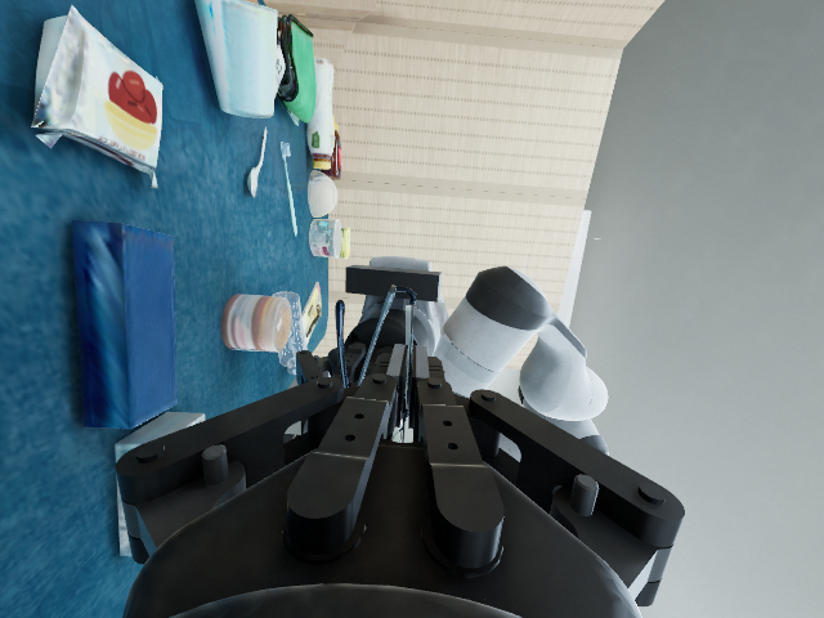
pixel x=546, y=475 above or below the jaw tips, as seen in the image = below
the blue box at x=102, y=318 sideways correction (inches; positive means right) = -9.0
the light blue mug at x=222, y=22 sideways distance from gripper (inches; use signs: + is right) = -7.9
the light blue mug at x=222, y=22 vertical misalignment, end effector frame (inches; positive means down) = -10.6
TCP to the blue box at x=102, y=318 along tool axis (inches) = 3.2
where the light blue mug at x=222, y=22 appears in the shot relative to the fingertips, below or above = above
